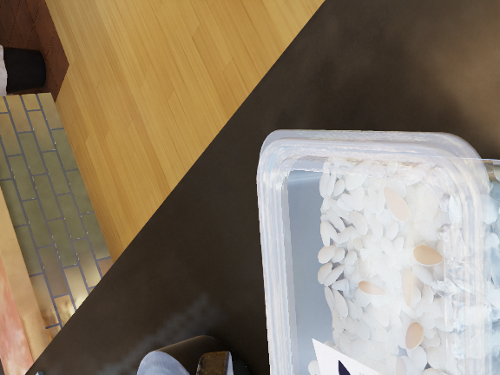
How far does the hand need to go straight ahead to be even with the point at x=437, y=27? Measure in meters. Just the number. 0.167
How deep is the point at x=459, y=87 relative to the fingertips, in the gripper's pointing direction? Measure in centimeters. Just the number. 15.7
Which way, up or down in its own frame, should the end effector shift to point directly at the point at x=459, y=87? up
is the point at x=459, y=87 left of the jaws no
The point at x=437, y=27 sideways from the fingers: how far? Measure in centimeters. 4.9 to the right
